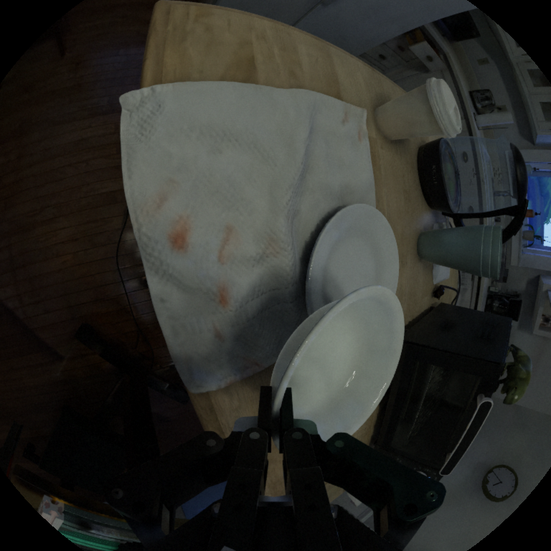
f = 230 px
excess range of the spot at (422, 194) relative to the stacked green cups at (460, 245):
8.7 centimetres
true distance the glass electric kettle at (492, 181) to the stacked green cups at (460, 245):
13.1 centimetres
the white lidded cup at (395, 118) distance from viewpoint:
24.0 centimetres
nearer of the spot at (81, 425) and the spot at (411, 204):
the spot at (411, 204)
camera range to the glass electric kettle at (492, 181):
23.8 centimetres
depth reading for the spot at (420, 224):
37.3 centimetres
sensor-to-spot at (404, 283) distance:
35.9 centimetres
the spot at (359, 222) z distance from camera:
24.7 centimetres
